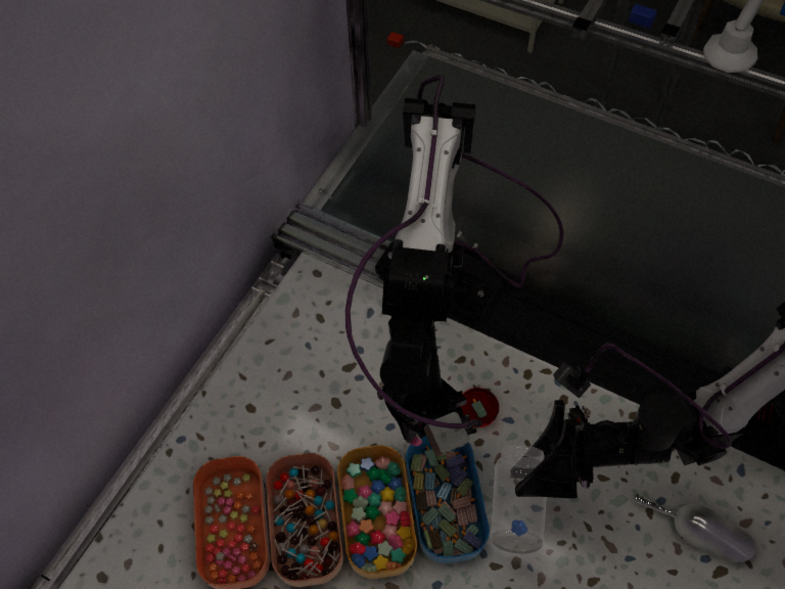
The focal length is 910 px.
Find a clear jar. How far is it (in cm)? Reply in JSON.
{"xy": [520, 526], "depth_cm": 119.5}
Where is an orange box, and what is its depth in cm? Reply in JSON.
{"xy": [208, 473], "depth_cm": 137.1}
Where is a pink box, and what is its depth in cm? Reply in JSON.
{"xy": [294, 461], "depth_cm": 137.1}
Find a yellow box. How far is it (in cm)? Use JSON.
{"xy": [343, 464], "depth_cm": 136.7}
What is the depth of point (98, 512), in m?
1.413
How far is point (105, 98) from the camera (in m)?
1.047
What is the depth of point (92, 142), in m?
1.057
